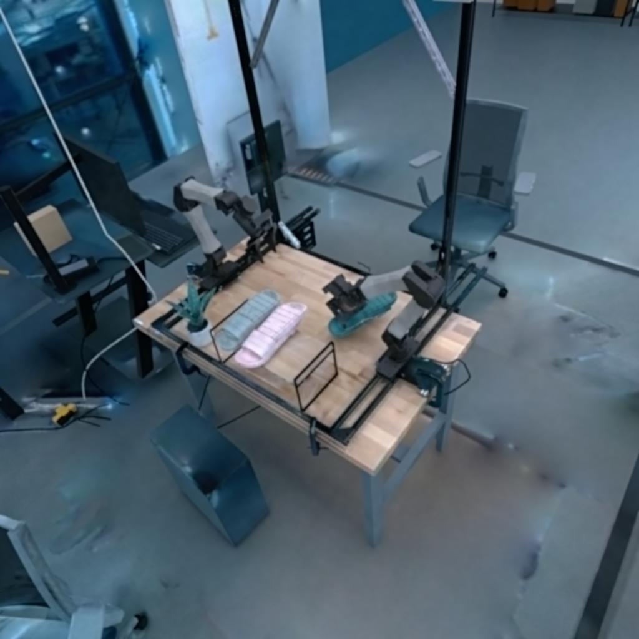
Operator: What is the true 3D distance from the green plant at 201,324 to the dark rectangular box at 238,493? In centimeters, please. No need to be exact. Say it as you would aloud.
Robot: seventy-two centimetres
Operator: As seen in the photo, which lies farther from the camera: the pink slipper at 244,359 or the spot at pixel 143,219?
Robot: the spot at pixel 143,219
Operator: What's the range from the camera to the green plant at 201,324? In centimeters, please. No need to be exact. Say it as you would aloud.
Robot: one hundred ninety-four centimetres
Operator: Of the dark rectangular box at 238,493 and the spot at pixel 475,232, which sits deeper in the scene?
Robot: the spot at pixel 475,232
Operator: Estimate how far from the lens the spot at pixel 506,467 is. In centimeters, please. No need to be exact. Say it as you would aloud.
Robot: two hundred thirty-seven centimetres
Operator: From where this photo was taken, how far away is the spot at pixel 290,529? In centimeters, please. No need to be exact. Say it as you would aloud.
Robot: two hundred twenty-seven centimetres
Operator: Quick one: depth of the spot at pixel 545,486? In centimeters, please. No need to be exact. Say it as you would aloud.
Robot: two hundred twenty-eight centimetres
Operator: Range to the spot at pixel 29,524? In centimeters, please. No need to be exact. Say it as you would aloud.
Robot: two hundred forty-two centimetres
